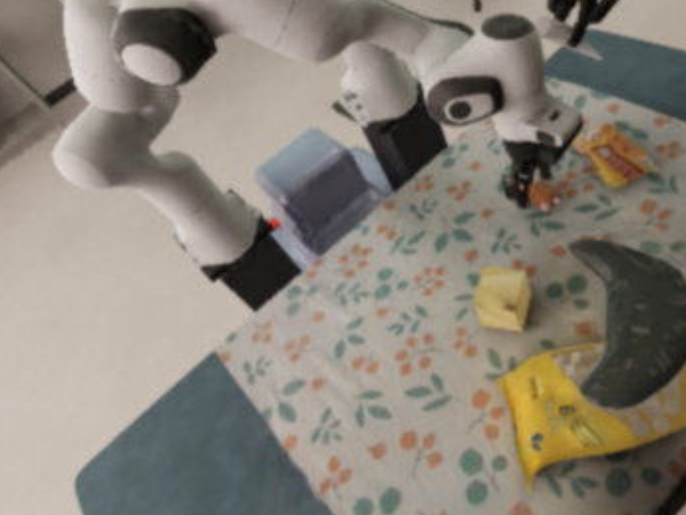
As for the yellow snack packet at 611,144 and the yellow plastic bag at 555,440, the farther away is the yellow snack packet.
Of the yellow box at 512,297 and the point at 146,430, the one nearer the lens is the yellow box at 512,297.
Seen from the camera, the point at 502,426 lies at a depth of twenty-nine inches.
